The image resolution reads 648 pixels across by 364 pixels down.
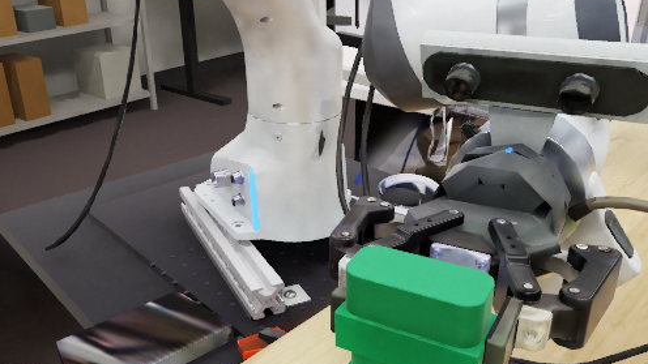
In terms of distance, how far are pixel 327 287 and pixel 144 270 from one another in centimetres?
24.5

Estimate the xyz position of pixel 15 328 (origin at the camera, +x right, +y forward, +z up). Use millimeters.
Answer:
(-928, 1834, -440)

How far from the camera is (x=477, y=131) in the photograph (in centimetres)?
42.8

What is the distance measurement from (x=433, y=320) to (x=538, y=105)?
17.7 cm

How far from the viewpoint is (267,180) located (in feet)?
2.39

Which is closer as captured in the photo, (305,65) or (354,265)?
(354,265)

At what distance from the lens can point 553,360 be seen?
0.53 meters

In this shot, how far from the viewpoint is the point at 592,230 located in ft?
1.33

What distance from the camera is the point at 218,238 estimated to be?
0.77 m

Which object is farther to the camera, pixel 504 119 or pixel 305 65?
pixel 305 65

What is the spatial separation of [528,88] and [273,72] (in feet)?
1.17

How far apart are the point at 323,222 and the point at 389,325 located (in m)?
0.49

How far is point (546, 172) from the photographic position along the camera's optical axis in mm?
379

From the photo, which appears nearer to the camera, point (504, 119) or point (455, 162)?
point (504, 119)

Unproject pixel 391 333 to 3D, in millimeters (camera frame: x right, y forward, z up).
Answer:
(28, 267, -63)

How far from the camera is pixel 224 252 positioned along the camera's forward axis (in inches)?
29.22

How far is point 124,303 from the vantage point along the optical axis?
744 millimetres

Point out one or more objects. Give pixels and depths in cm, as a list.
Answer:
- dark glossy box (84,358): 62.2 cm
- small green toy brick (444,347): 25.7 cm
